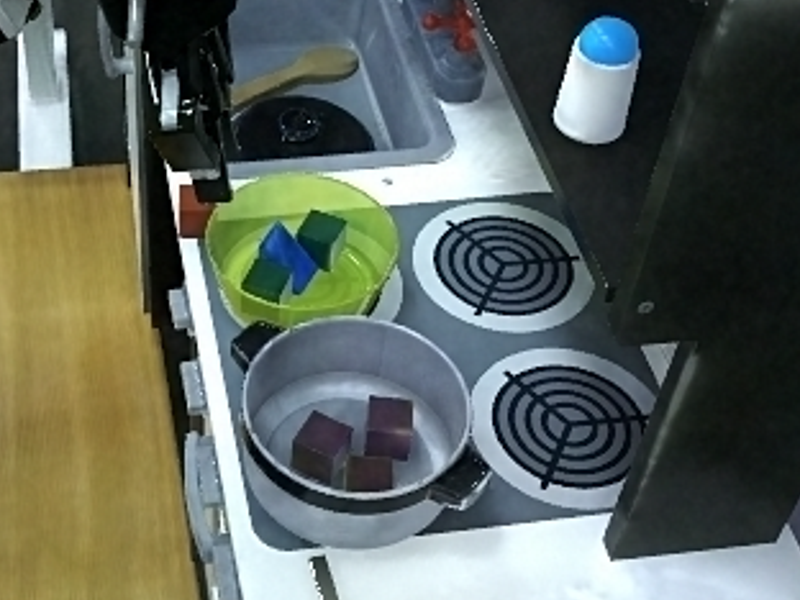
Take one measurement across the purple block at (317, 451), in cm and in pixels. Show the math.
Physical size ≈ 3.4 cm
Opposite edges: (307, 474), (333, 420)
Size in the image = sqrt((333 - 307)^2 + (474 - 420)^2) = 60 px
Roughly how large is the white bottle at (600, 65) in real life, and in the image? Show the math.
Physical size ≈ 6.2 cm
Opposite edges: (584, 143), (611, 17)
Size in the image = sqrt((611 - 584)^2 + (143 - 17)^2) = 129 px
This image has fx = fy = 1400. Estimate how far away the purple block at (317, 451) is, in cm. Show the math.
Distance from the camera = focal length * physical size / size in the image = 1400 * 3.4 / 60 = 79.3 cm
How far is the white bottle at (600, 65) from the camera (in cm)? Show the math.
Distance from the camera = focal length * physical size / size in the image = 1400 * 6.2 / 129 = 67.3 cm
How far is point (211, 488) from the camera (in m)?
0.85
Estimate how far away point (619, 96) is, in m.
0.66
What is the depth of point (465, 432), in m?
0.74
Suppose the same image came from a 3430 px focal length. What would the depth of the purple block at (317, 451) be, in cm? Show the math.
Distance from the camera = focal length * physical size / size in the image = 3430 * 3.4 / 60 = 194.4 cm
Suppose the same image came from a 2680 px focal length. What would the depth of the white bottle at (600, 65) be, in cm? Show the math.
Distance from the camera = focal length * physical size / size in the image = 2680 * 6.2 / 129 = 128.8 cm
